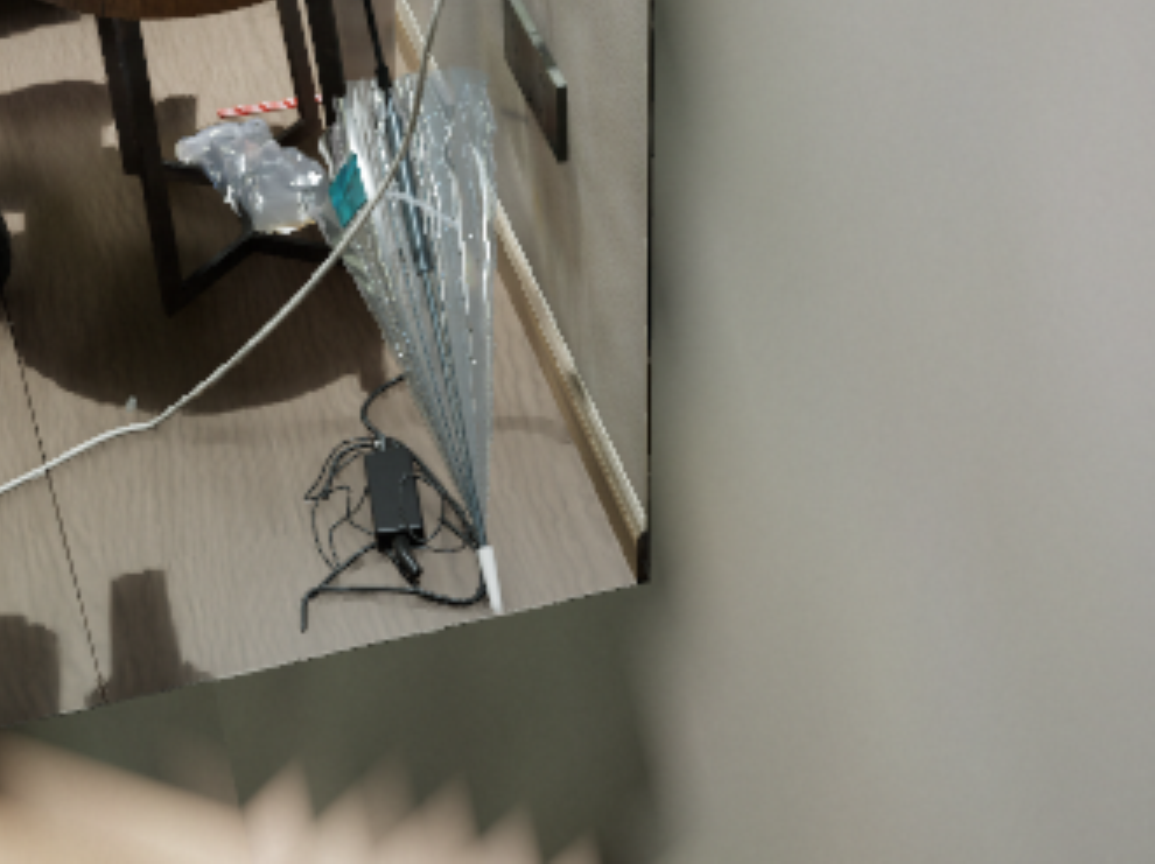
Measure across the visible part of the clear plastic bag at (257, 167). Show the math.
True span ≈ 8.5 cm
Opposite edges: (229, 202), (278, 143)
Span in pixels = √((278 − 229)² + (202 − 143)²) = 77 px
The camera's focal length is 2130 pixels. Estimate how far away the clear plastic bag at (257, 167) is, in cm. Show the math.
Depth = focal length × true span / span in pixels = 2130 × 8.5 / 77 = 235.1 cm
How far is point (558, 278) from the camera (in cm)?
200.7
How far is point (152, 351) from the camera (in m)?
2.201
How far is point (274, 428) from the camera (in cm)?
209.5
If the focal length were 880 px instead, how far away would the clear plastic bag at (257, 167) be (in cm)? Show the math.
Depth = focal length × true span / span in pixels = 880 × 8.5 / 77 = 97.1 cm
